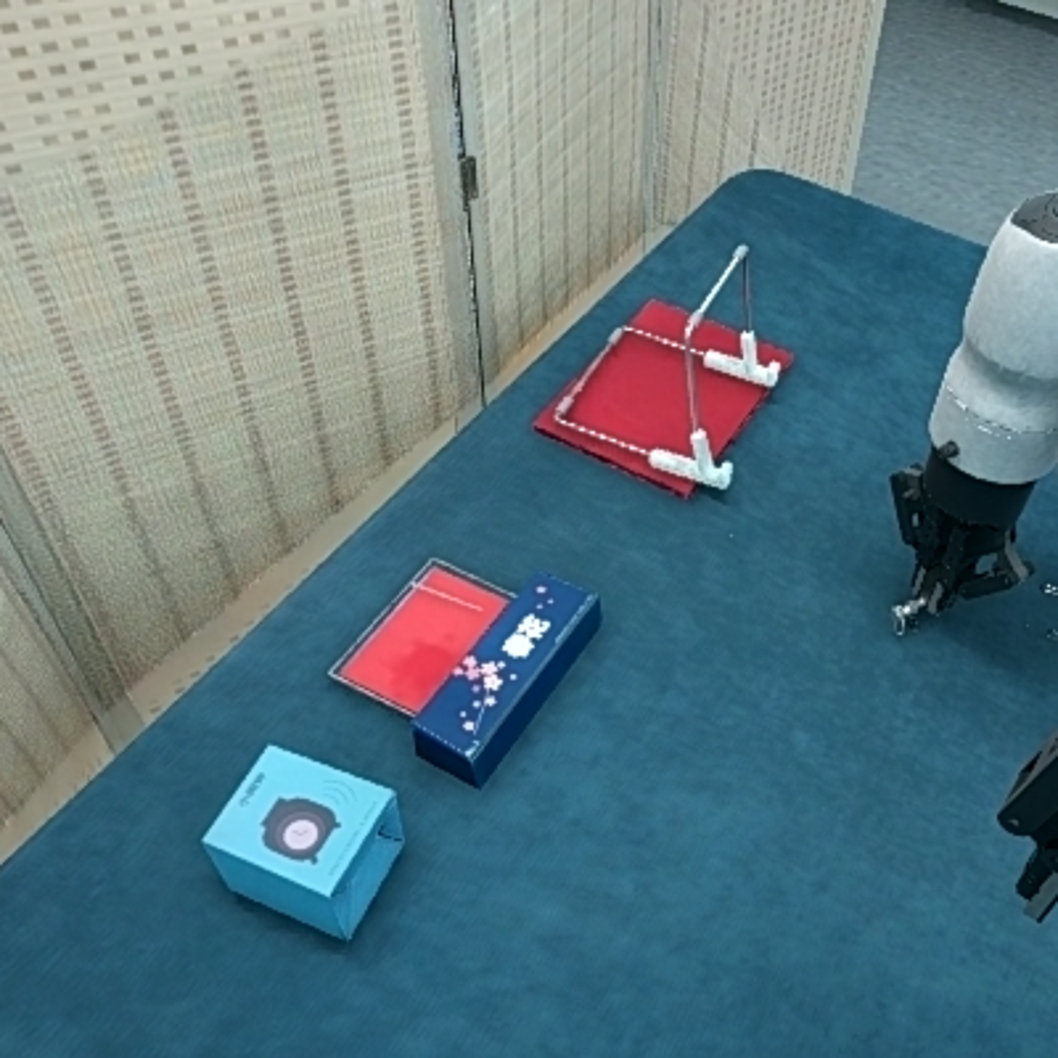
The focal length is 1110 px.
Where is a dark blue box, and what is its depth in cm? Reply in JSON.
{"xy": [517, 670], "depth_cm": 77.7}
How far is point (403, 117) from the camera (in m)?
1.00
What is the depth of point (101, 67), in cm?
83.8
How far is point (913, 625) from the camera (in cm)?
88.7
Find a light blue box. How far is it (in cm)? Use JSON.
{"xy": [326, 871], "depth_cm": 63.3}
